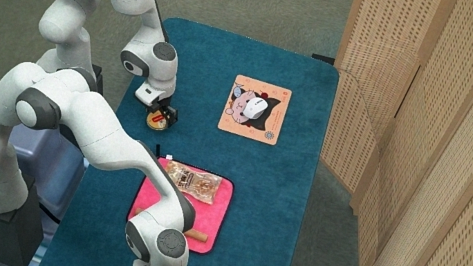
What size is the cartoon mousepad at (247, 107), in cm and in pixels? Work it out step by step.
Physical size: about 20.2 cm
Endpoints: (227, 101), (283, 118)
Apparent size = sqrt((283 - 227)^2 + (118 - 101)^2) = 59 px
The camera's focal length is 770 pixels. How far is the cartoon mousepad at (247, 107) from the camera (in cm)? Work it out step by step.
Depth = focal length * physical size / apparent size = 770 * 20.2 / 59 = 263.6 cm
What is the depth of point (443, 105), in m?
2.320
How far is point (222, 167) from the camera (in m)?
2.506
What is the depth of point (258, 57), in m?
2.817
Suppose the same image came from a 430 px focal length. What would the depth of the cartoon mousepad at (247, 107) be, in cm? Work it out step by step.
Depth = focal length * physical size / apparent size = 430 * 20.2 / 59 = 147.2 cm
